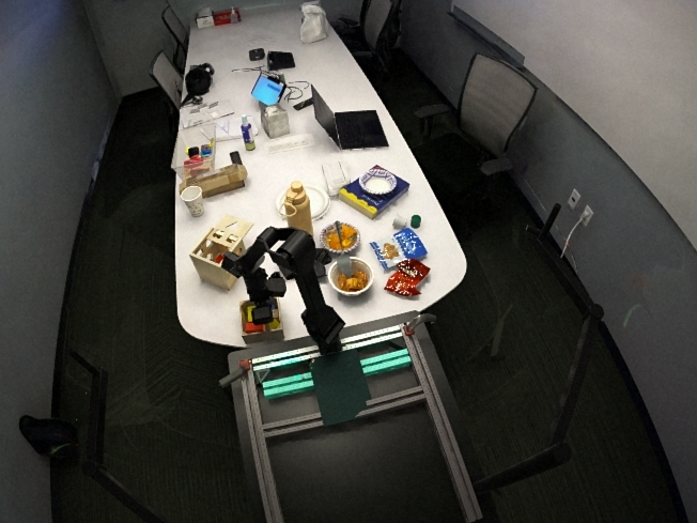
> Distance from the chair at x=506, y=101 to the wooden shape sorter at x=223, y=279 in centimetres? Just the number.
182
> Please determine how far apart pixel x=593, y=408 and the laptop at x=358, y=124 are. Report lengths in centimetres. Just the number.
197
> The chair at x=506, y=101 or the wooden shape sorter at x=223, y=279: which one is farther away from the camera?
chair
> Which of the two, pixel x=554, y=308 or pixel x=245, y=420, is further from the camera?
pixel x=554, y=308
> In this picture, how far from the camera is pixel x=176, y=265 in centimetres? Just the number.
145
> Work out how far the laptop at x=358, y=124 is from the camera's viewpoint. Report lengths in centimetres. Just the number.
198
